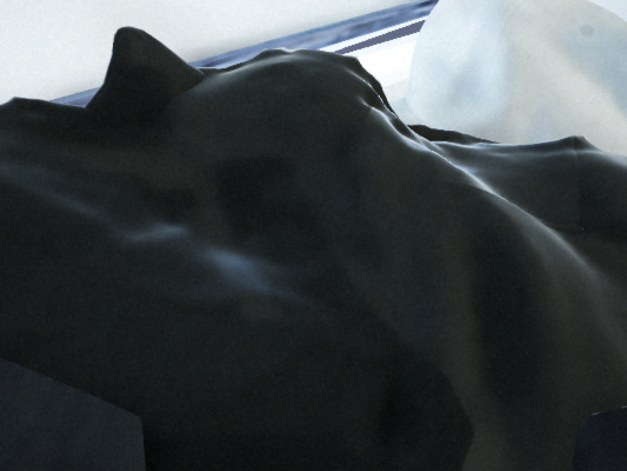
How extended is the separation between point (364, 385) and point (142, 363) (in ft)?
0.17

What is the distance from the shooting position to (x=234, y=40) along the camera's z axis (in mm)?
273

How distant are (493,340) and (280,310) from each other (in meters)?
0.05

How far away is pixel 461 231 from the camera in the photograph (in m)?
0.13

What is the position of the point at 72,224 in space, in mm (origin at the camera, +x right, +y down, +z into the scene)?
(-70, -3, 123)

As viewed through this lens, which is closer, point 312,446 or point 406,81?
point 312,446

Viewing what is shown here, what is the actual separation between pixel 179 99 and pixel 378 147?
86 millimetres

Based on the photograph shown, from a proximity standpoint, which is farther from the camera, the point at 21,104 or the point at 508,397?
the point at 21,104

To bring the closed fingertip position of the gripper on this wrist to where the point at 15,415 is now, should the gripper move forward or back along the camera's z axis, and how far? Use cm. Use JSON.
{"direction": "back", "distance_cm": 3.5}

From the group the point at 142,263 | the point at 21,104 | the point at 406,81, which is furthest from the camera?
the point at 406,81

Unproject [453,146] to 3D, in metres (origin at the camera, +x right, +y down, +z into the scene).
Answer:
(0.055, -0.035, 0.175)

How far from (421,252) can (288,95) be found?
0.260 feet

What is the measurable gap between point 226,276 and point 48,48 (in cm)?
16.8

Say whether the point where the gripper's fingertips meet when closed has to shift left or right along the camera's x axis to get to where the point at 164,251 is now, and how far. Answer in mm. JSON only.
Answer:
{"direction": "left", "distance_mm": 53}

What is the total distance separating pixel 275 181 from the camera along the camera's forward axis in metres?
0.15

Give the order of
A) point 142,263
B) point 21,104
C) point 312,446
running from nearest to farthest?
point 312,446 < point 142,263 < point 21,104

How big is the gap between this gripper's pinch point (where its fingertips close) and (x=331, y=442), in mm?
26

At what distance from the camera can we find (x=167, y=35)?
24.2 cm

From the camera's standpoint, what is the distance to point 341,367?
0.11 meters

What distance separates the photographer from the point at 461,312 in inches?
4.51

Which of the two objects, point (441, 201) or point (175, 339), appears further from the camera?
point (441, 201)

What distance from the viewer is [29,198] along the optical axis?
121 mm

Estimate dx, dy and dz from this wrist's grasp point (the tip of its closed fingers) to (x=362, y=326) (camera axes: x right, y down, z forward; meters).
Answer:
(0.005, -0.011, 0.043)

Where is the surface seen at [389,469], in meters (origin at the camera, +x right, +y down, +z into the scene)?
(0.017, 0.051, 0.096)

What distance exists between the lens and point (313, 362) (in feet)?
0.35

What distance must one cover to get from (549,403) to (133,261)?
110 mm

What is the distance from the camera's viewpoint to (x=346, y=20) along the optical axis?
12.66 inches
